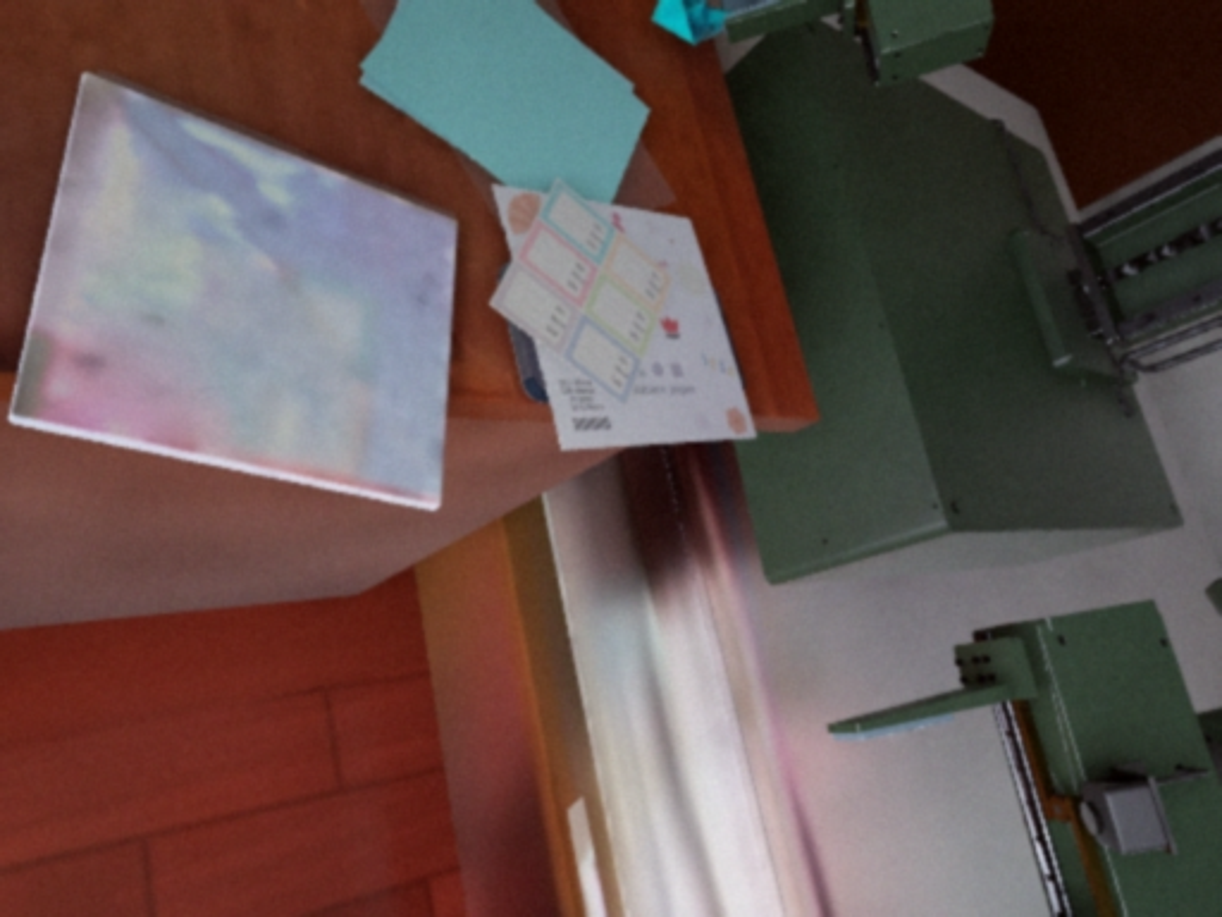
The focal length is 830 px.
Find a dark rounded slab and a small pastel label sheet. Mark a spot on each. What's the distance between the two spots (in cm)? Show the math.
Dark rounded slab: pixel (531, 366), depth ≈ 41.0 cm
Small pastel label sheet: pixel (593, 304), depth ≈ 44.5 cm
Offset in the image plane ≈ 4.8 cm
Depth offset = 44.5 - 41.0 = 3.5 cm
Straight-line distance = √(offset in the image plane² + depth offset²) = √(4.8² + 3.5²) = 5.9 cm
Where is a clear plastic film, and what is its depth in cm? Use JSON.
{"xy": [647, 180], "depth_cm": 53.3}
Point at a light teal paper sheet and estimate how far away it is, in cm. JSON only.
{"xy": [511, 108], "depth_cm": 46.8}
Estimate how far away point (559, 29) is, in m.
0.52
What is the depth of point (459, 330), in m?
0.40
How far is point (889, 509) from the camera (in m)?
0.67
